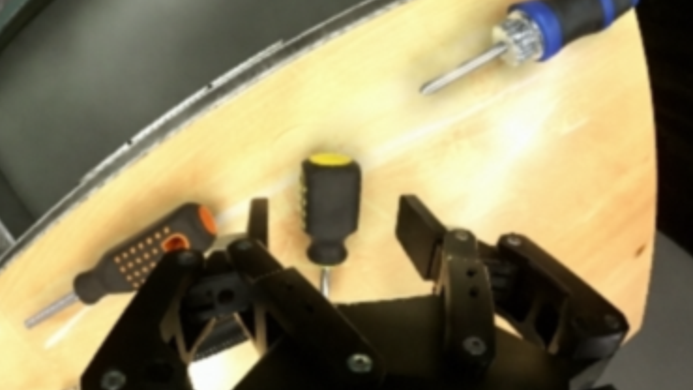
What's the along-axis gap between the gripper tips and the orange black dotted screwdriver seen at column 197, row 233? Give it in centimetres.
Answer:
1.6 cm
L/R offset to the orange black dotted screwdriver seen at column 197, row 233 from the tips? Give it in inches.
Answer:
left: 2.6 in
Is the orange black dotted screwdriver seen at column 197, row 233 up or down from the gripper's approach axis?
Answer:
down
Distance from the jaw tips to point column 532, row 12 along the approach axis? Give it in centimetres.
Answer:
1.2 cm
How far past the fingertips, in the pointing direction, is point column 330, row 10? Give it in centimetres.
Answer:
25.2 cm
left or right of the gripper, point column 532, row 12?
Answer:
right
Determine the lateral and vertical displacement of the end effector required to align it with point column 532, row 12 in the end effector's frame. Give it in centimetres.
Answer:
right: 10.5 cm, up: 10.3 cm
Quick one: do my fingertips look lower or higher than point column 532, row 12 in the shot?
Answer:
lower
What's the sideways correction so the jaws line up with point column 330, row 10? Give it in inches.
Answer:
right: 1.6 in
